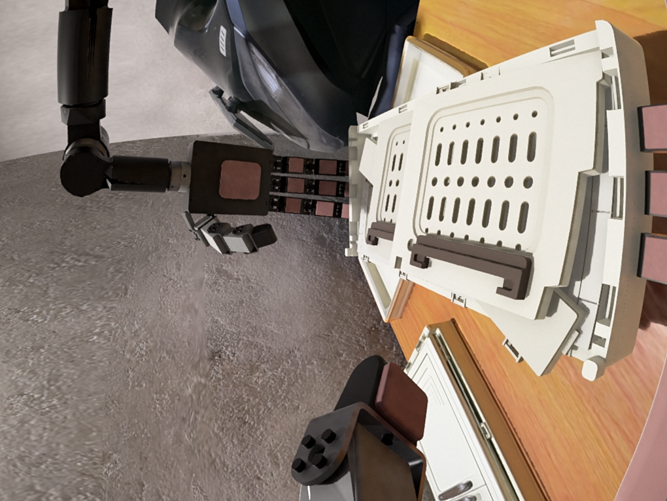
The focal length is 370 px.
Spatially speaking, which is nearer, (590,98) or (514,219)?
(590,98)

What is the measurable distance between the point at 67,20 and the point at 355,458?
0.521 metres

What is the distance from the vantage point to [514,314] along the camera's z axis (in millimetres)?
244

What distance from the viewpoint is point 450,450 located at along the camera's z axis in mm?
442

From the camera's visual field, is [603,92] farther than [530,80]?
No

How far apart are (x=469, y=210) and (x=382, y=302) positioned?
470 millimetres

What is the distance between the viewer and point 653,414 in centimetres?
1.3

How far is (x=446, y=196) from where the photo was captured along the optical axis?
0.306m

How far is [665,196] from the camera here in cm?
13.8

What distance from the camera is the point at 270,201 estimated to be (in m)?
0.586

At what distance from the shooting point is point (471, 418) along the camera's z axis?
403 mm

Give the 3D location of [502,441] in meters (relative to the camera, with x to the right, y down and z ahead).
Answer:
(0.203, 0.235, 0.372)

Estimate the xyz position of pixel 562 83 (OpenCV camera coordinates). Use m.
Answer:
(0.150, -0.111, 0.191)

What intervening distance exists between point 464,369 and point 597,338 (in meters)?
0.283

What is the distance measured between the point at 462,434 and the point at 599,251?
1.082 ft

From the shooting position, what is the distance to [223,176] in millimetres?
521

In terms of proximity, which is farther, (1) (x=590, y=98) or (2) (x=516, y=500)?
(2) (x=516, y=500)
